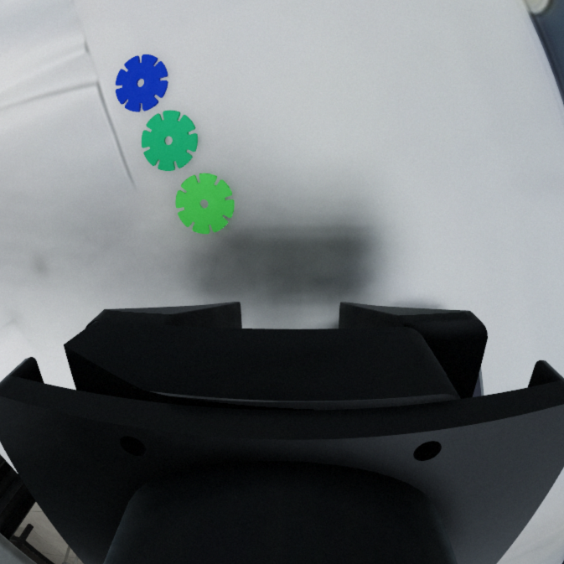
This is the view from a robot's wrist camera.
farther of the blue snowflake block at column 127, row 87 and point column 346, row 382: blue snowflake block at column 127, row 87
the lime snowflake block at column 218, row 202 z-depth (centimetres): 18.5
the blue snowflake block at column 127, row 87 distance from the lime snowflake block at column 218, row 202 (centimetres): 8.3
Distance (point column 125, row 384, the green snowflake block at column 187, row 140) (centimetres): 14.9
